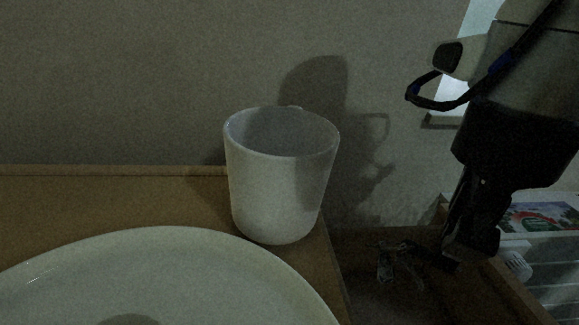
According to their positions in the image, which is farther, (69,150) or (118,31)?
(69,150)

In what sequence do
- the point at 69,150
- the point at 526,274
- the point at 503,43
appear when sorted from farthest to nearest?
the point at 526,274, the point at 69,150, the point at 503,43

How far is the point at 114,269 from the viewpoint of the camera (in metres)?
0.217

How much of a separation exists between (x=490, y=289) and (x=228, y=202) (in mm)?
319

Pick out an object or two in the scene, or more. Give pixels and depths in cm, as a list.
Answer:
- white mug (289,190): 21.1 cm
- keys (406,261): 30.8 cm

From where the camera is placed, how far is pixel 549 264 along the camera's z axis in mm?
537

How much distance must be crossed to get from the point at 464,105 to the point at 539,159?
0.362m

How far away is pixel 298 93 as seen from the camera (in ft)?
1.379

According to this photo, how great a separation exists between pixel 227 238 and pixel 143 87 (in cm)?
26.4

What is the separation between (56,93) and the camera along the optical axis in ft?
1.233

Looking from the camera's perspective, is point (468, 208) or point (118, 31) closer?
point (468, 208)

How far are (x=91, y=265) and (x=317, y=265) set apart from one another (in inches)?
6.87

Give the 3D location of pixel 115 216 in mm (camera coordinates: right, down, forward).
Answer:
(-163, 50, 271)

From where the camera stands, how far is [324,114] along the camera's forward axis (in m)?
0.444

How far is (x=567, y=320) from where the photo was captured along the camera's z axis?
68.6 centimetres

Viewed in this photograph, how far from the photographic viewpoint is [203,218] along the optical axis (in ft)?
0.916

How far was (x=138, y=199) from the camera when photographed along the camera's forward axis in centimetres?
29.4

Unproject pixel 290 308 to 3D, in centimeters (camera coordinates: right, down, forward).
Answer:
(0.1, 10.3, 20.5)
